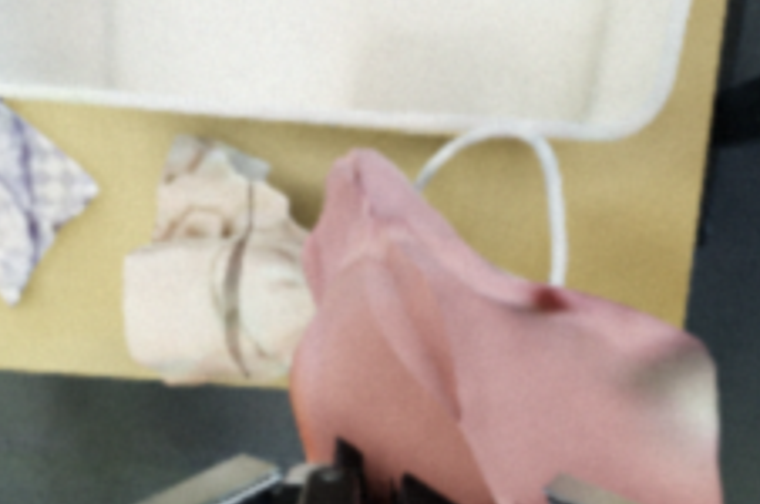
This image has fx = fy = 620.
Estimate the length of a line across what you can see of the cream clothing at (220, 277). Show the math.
Actual size ≈ 18.2 cm
Opposite edges: (220, 141), (220, 378)
Apparent size = 378 - 141 = 237 px
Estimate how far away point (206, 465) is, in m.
1.482
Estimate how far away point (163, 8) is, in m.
0.463
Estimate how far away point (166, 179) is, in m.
0.442
